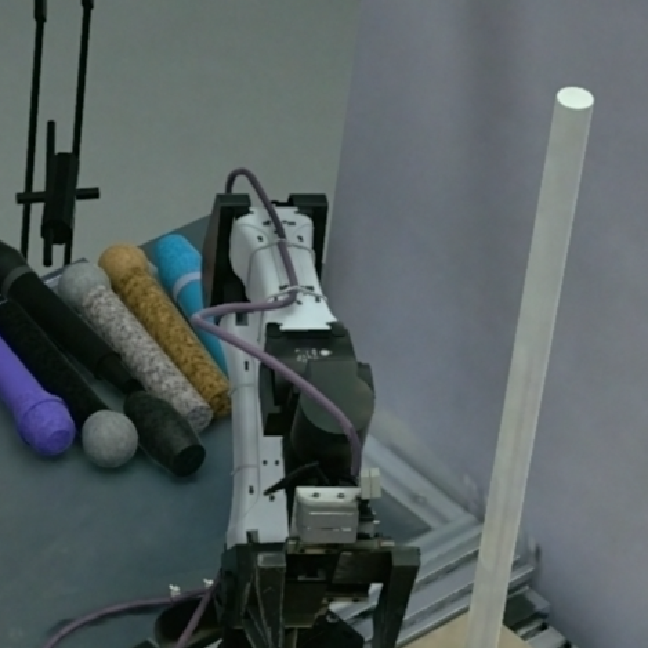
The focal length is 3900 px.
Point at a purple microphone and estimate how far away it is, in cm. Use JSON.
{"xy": [42, 417], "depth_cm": 347.7}
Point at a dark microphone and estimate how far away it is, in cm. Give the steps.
Pixel: (159, 427)
Edge pixels: (128, 397), (198, 468)
Apparent span = sqrt((198 - 128)^2 + (468 - 397)^2) = 100 px
True span ≈ 9.4 cm
Depth = focal length * true span / apparent span = 3900 * 9.4 / 100 = 366.6 cm
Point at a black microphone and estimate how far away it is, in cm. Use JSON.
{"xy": [37, 300], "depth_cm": 362.6}
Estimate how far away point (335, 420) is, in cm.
291.0
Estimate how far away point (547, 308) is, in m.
2.73
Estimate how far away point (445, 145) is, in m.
3.32
